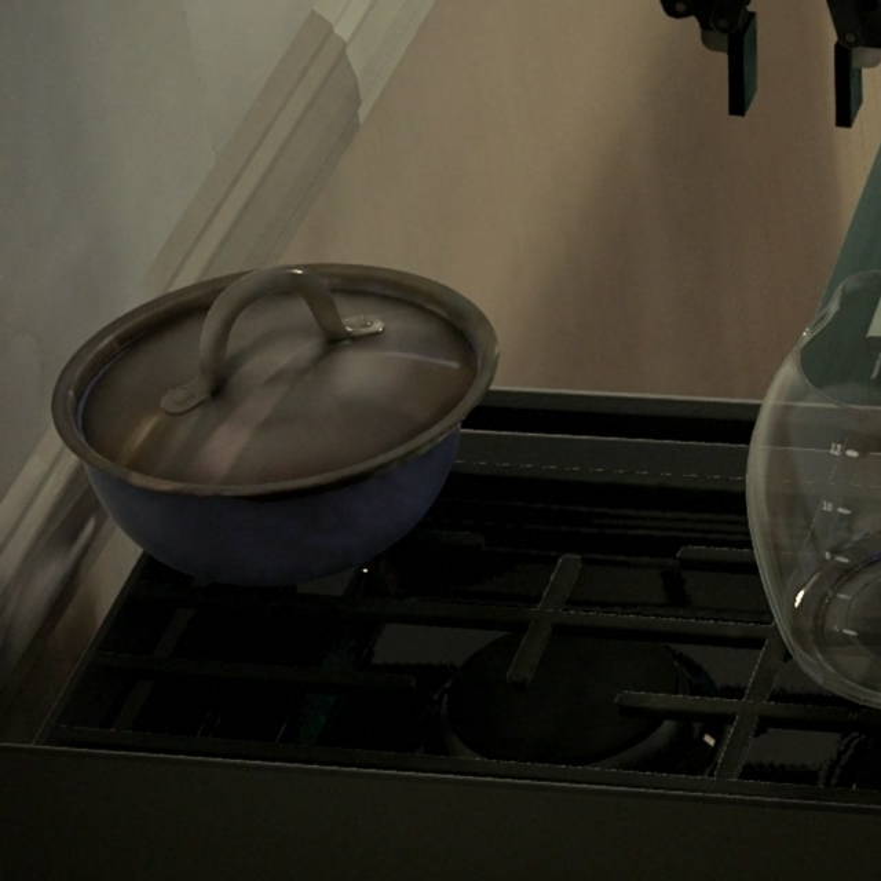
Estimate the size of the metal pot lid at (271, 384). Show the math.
Physical span ≈ 19.5 cm
Edge pixels: (55, 426), (498, 341)
Apparent span = sqrt((498 - 55)^2 + (426 - 341)^2) = 451 px
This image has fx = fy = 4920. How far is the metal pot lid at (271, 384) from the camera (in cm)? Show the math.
Distance from the camera = focal length * physical span / apparent span = 4920 * 19.5 / 451 = 212.7 cm
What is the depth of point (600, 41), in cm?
303.3
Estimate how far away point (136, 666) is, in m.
2.102
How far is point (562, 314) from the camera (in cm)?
299.1
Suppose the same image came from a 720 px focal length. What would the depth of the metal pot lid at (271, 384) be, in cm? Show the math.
Distance from the camera = focal length * physical span / apparent span = 720 * 19.5 / 451 = 31.1 cm
